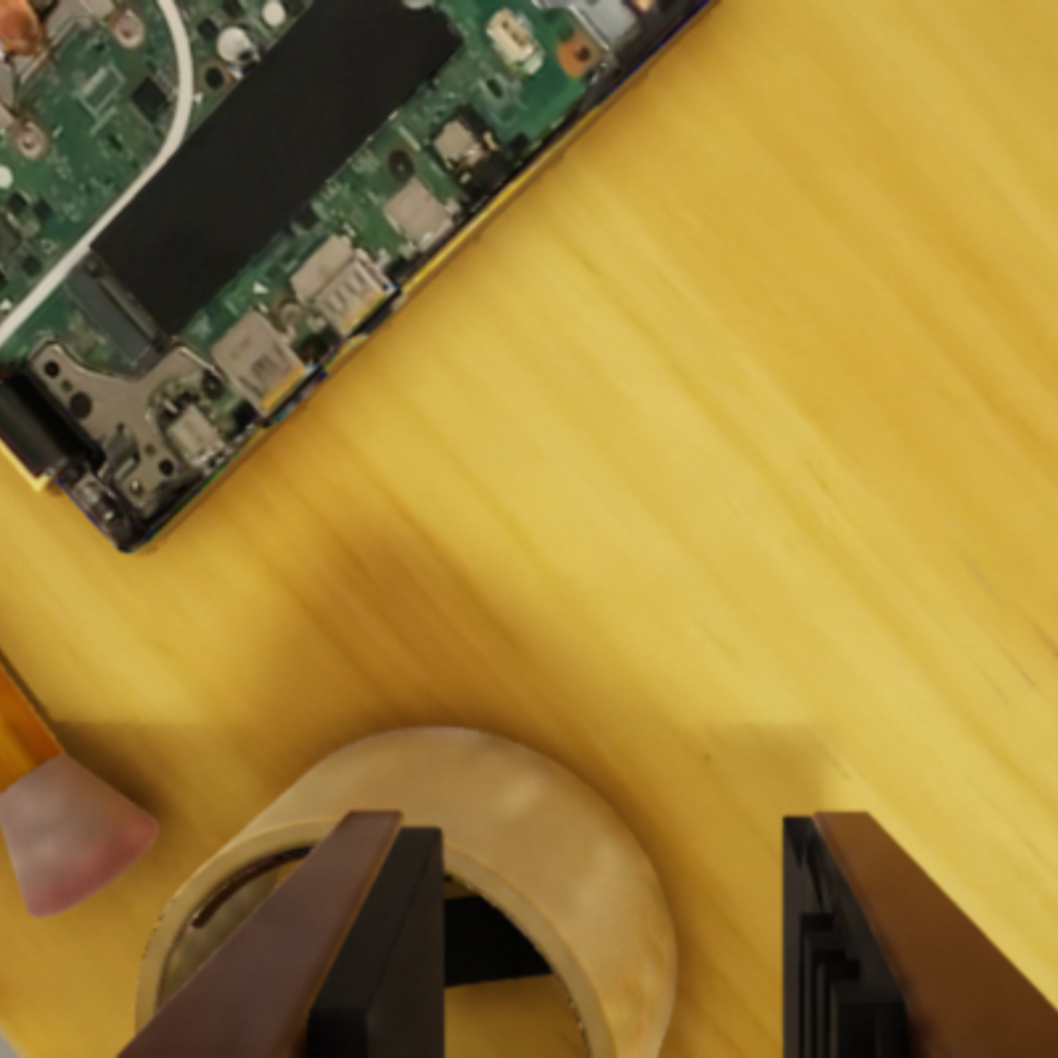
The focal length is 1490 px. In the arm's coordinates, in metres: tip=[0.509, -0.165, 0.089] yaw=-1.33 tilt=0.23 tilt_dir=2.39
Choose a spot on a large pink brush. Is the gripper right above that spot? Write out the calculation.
Large pink brush: at (56, 794)
Spot straight below the gripper: (784, 539)
Error right in the image ~ -0.137 m
Error up in the image ~ -0.052 m
Image right, in the arm's axes = (cos(yaw), sin(yaw)) = (cos(-1.33), sin(-1.33)) = (0.238, -0.971)
Image up, in the arm's axes = (-sin(yaw), cos(yaw)) = (0.971, 0.238)
Move = error right * image right + error up * image up = -0.137 * (0.238, -0.971) + (-0.052) * (0.971, 0.238) = (-0.083, 0.121) m
Goal = tip + move = (0.509, -0.165) + (-0.083, 0.121) = (0.426, -0.044) m
Distance to move = sqrt((-0.083)**2 + 0.121**2) = 0.147 m
Lined up (within 0.02 m)? 0.147 >= 0.02, so no
